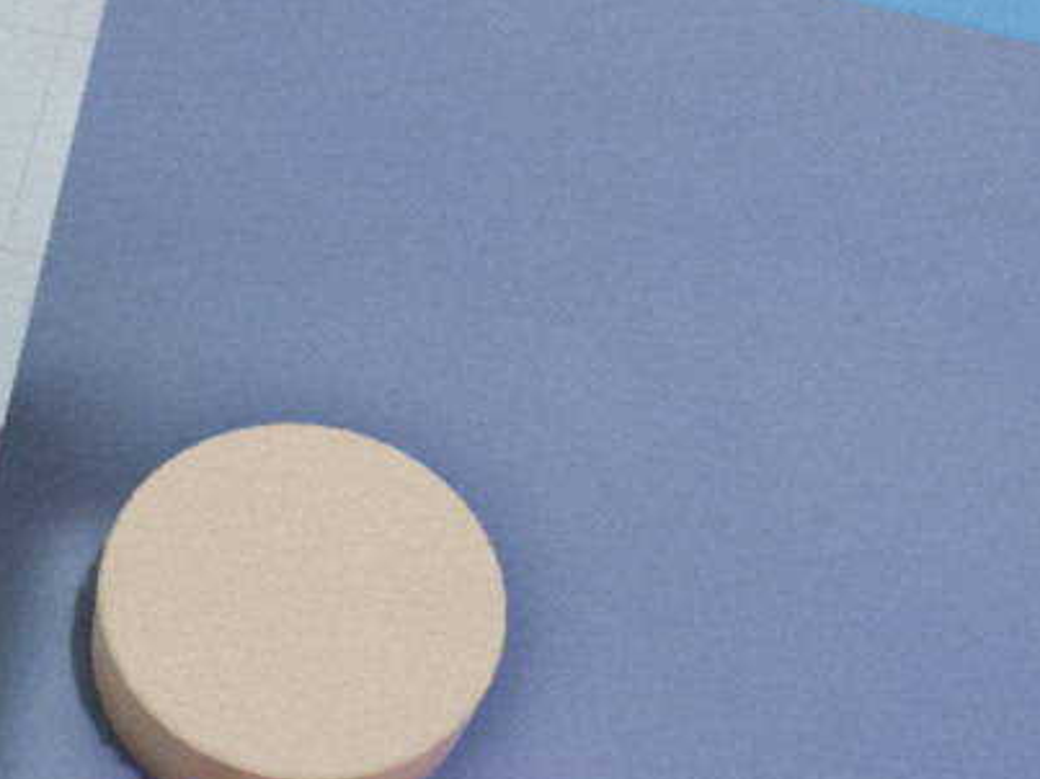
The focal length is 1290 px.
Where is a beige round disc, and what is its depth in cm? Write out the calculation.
Pixel: (331, 586)
Endpoints: (110, 534), (472, 715)
Size in pixels = sqrt((472 - 110)**2 + (715 - 534)**2) = 405 px
Real size ~ 4.3 cm
Depth = focal length * real size / size in pixels = 1290 * 4.3 / 405 = 13.7 cm
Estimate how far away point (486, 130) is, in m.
0.224
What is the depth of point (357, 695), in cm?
13.2
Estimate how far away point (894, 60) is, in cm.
28.5
